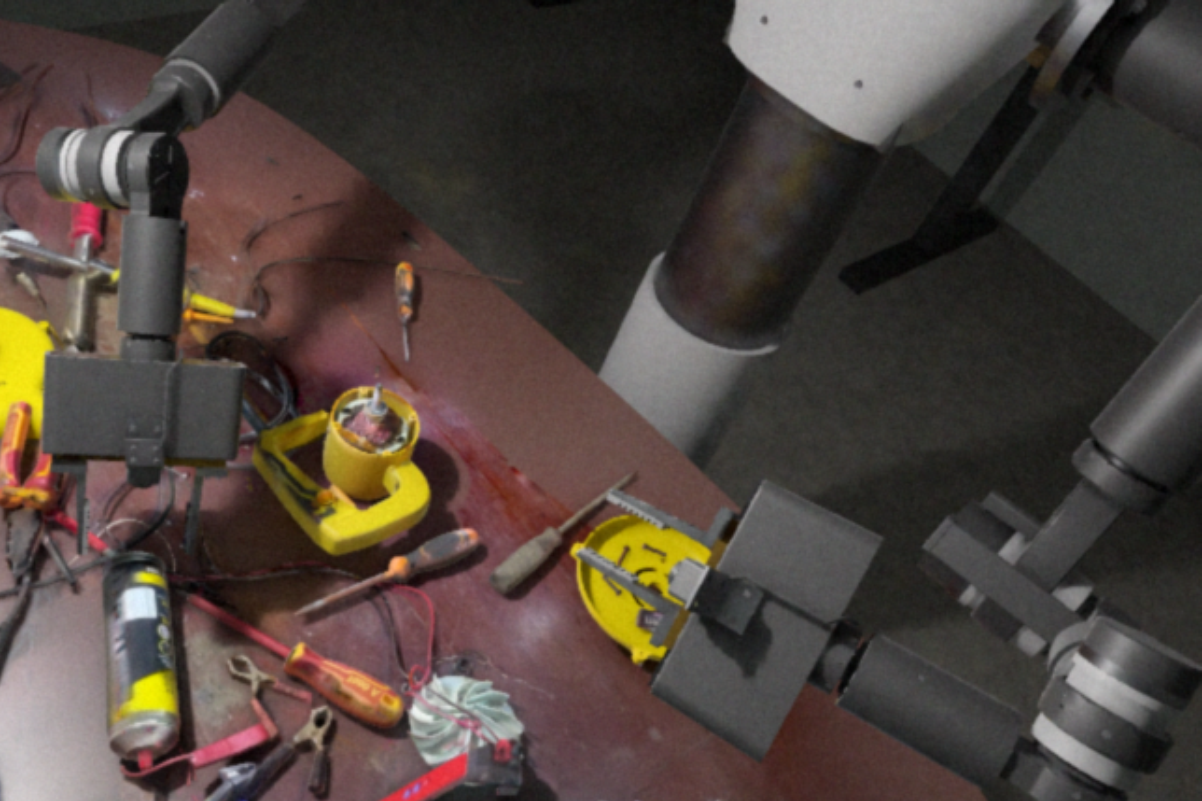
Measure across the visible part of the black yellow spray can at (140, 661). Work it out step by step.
Actual span: about 5.3 cm
Edge pixels: (104, 663), (175, 660)
Span in pixels = sqrt((175 - 104)^2 + (663 - 660)^2) = 71 px
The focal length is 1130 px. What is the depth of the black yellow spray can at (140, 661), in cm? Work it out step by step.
Depth = focal length * actual span / span in pixels = 1130 * 5.3 / 71 = 84.4 cm
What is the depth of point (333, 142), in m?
2.68
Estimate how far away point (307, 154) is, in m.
1.43
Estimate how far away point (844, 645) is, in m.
0.64
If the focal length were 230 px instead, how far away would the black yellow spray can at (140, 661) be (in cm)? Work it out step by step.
Depth = focal length * actual span / span in pixels = 230 * 5.3 / 71 = 17.2 cm
